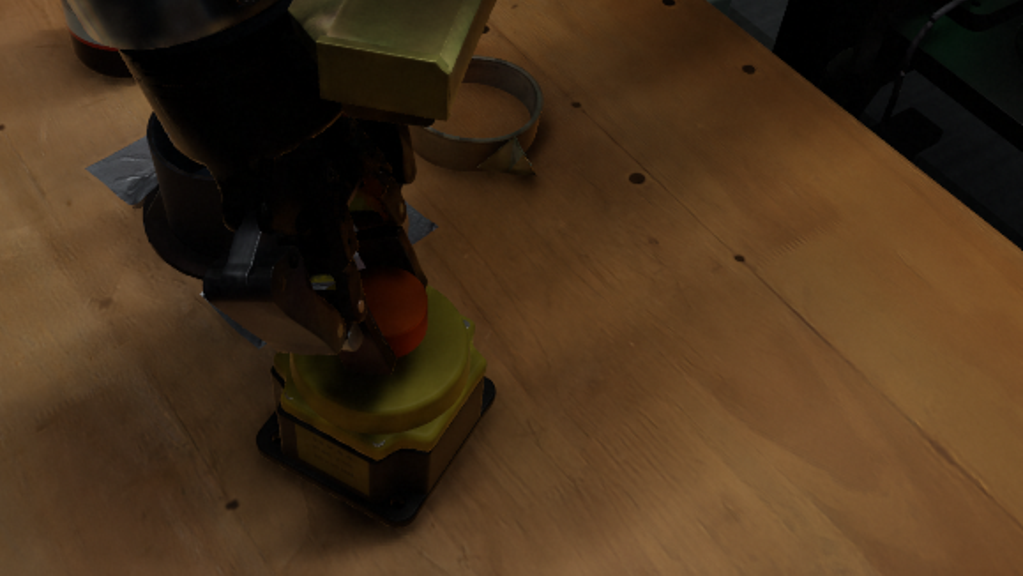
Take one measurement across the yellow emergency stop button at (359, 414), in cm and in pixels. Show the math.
Physical size ≈ 10.4 cm
Opposite edges: (314, 483), (441, 293)
Apparent size = √((441 - 314)² + (483 - 293)²) = 229 px
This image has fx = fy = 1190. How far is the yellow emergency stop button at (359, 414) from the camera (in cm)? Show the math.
Depth = focal length × physical size / apparent size = 1190 × 10.4 / 229 = 54.0 cm
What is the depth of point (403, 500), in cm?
53.5
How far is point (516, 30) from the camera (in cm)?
77.7
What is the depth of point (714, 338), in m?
0.618
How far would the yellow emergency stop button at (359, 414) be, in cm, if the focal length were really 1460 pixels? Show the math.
Depth = focal length × physical size / apparent size = 1460 × 10.4 / 229 = 66.3 cm
